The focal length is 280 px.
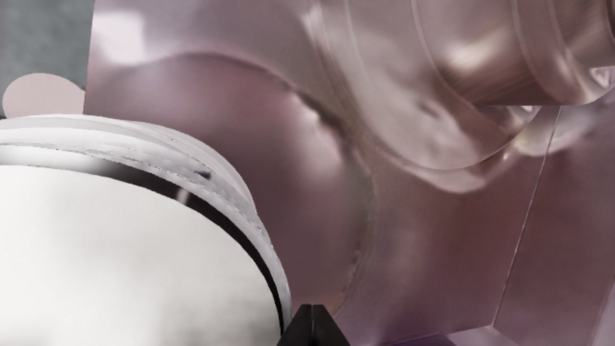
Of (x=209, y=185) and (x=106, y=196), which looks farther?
(x=209, y=185)

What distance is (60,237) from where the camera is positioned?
0.213 ft

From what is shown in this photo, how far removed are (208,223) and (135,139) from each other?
0.036 meters

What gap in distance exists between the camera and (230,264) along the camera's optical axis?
8.5cm

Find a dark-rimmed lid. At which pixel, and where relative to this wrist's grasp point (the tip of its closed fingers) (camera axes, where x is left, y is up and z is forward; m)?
(130, 174), offset (0.046, 0.054, -0.037)

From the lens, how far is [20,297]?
0.210 feet

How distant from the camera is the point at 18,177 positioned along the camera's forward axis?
60mm

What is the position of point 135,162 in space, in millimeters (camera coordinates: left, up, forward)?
(45, 3, 73)

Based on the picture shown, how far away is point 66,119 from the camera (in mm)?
94

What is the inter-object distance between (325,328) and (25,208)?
0.275 ft

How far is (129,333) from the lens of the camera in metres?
0.076

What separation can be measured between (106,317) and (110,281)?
0.010 metres

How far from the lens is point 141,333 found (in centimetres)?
7.7

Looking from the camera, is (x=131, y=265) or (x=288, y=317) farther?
(x=288, y=317)

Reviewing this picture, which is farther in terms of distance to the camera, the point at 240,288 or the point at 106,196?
the point at 240,288

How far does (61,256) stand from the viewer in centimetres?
6.6

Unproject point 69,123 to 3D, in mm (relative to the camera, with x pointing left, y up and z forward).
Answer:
(79, 16, 93)

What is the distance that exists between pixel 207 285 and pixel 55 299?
3.5 centimetres
